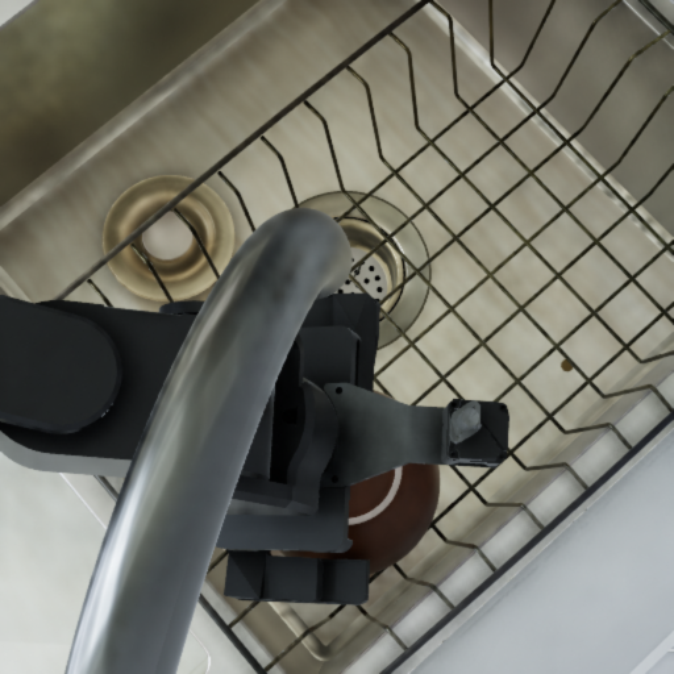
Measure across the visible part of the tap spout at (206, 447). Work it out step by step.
True size ≈ 2.2 cm
Edges: (147, 422), (243, 464)
Apparent size = √((243 - 147)² + (464 - 422)²) = 105 px
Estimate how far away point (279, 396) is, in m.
0.509
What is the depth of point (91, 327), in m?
0.441
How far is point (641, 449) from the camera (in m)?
0.608
